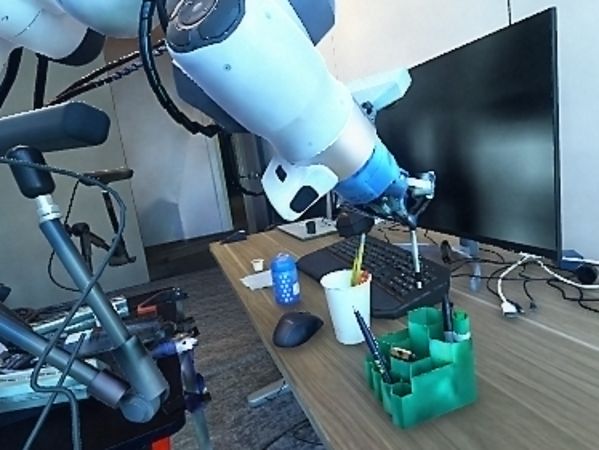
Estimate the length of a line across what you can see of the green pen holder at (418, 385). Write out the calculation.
True span ≈ 12.1 cm
Edge pixels: (406, 328), (441, 414)
Apparent span = √((441 − 406)² + (414 − 328)²) = 93 px
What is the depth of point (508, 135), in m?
0.682
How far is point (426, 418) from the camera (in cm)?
43.3
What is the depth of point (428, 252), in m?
1.060
